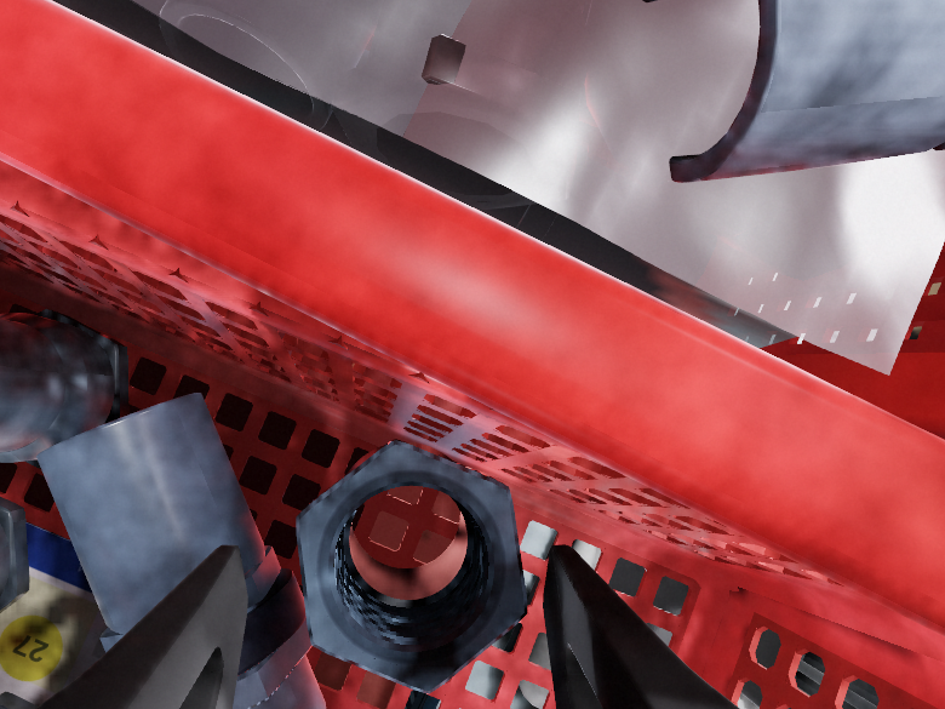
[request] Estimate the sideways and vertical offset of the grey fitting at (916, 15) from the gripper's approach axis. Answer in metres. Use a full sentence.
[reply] Aligning the claw with the grey fitting at (916, 15) in the gripper frame takes 0.062 m to the right and 0.081 m up.
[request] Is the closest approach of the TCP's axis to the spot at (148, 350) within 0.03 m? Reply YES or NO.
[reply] NO
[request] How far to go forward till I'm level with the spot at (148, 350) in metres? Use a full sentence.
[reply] The along-axis distance from the fingertips to the spot at (148, 350) works out to 0.065 m.
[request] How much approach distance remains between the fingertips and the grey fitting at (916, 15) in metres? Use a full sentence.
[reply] In the pointing direction, the distance still to close between the jaws and the grey fitting at (916, 15) is 0.011 m.
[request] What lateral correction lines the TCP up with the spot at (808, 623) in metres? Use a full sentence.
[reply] Centering the tool tip on the spot at (808, 623) calls for a sideways translation of 0.084 m to the right.
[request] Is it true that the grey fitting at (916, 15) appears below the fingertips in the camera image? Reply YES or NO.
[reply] NO.
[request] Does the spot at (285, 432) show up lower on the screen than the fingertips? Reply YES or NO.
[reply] NO.
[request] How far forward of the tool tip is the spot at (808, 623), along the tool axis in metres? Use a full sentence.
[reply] Counting only the direction the gripper points, the spot at (808, 623) is ahead of the jaw tips by 0.013 m.
